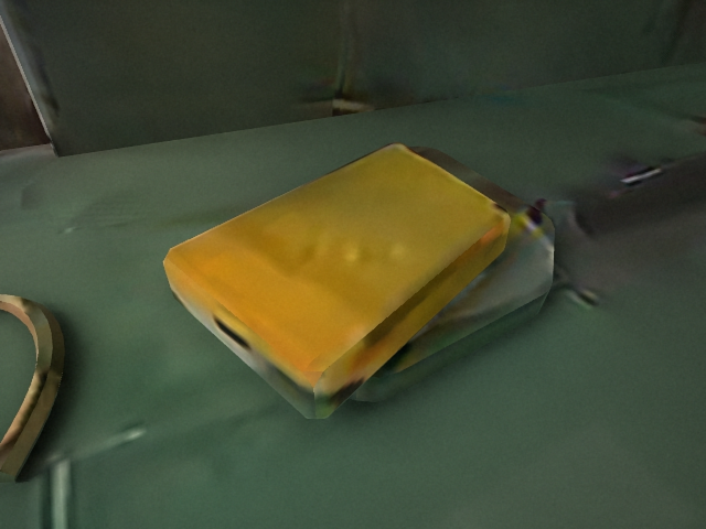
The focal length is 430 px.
<question>What distance separates the yellow sponge at [341, 299] from the camera?
(A) 60 millimeters
(B) 122 millimeters
(C) 247 millimeters</question>
<answer>B</answer>
<question>At what distance from the camera does pixel [546, 265] appear?
(A) 84 millimeters
(B) 175 millimeters</question>
<answer>B</answer>
<question>How far away does the thin curved band at [28, 312] sit from the point where this was shot?
(A) 72 millimeters
(B) 147 millimeters</question>
<answer>B</answer>
<question>What's the z-distance of pixel [18, 439] from the camera?
(A) 114 millimeters
(B) 179 millimeters
(C) 281 millimeters</question>
<answer>A</answer>
<question>How far off is pixel [309, 233] from whoever took this picture?
(A) 145 millimeters
(B) 677 millimeters
(C) 313 millimeters</question>
<answer>A</answer>
<question>Can you measure the yellow sponge at [341, 299] to the thin curved band at [28, 312]?
(A) 111 millimeters
(B) 54 millimeters
(C) 460 millimeters
(D) 226 millimeters</question>
<answer>A</answer>
